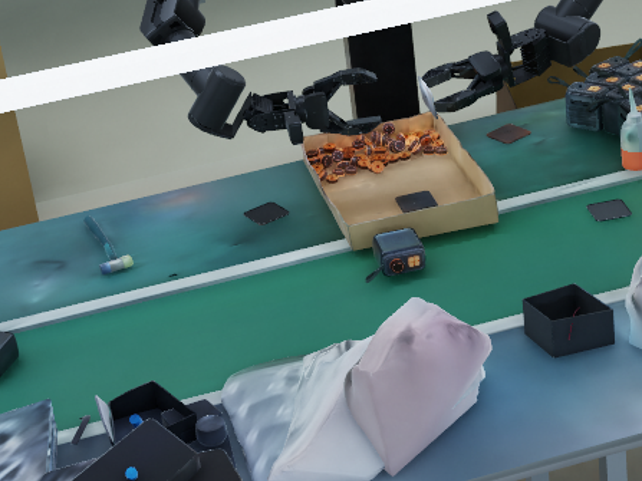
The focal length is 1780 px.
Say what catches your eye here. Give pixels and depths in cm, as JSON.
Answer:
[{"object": "cardboard box", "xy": [451, 175], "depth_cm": 371.2}, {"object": "open black box", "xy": [576, 325], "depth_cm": 304.3}]

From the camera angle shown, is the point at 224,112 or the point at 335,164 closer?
the point at 224,112

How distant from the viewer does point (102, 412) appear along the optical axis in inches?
116.01

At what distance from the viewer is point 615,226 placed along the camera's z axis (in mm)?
3466

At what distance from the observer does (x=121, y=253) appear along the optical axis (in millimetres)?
3594

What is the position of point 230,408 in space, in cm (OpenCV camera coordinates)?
(-15.5, 28.7, 303.4)

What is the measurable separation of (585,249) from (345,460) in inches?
32.33

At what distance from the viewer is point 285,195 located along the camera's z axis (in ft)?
12.248

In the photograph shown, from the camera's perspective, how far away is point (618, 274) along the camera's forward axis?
330.1cm

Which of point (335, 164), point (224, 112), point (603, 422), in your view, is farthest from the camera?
point (335, 164)

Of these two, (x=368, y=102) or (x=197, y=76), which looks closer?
(x=197, y=76)

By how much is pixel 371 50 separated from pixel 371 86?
8.9cm

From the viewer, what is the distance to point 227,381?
10.218 ft

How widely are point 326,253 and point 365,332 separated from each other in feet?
1.009

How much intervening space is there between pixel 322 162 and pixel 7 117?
1687mm

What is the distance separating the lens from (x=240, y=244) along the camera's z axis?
356.6 cm

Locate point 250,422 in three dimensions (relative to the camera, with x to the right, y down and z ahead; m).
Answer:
(-0.118, 0.306, 2.983)

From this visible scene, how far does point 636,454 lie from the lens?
400.7 cm
